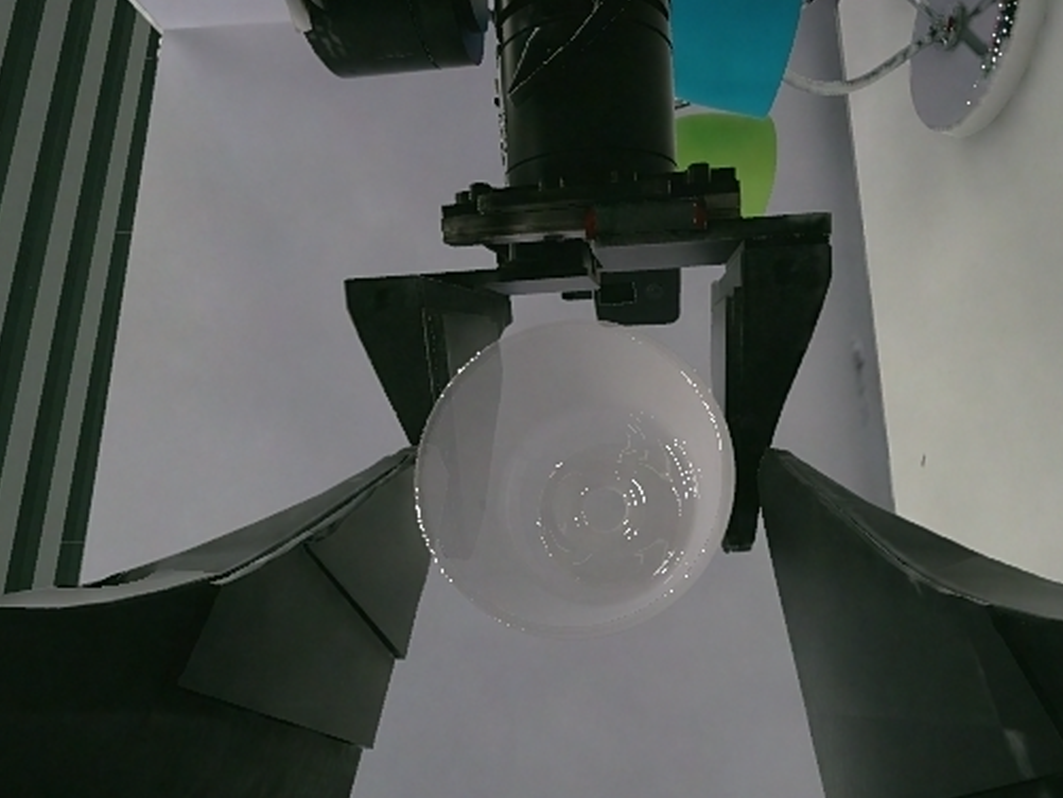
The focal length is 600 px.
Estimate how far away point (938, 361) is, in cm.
53.4
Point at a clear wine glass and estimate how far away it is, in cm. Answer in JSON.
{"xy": [605, 446], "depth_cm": 20.1}
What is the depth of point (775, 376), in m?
0.151
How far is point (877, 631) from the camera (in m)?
0.086
